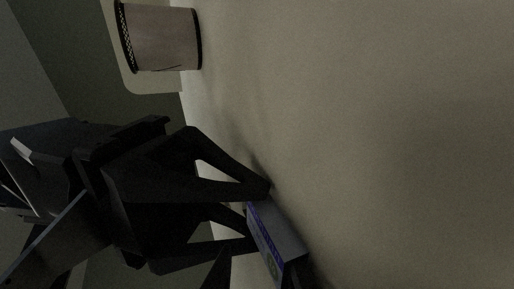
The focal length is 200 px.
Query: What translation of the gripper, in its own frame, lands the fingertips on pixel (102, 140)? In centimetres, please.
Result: 9 centimetres to the left, 6 centimetres up and 3 centimetres forward
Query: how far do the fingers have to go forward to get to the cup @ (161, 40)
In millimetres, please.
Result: 212 millimetres
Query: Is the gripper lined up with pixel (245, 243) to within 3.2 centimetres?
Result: yep
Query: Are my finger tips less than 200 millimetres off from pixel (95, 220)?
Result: yep
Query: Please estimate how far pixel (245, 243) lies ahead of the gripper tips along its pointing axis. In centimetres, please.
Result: 2 centimetres
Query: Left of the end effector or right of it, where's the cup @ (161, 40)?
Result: left
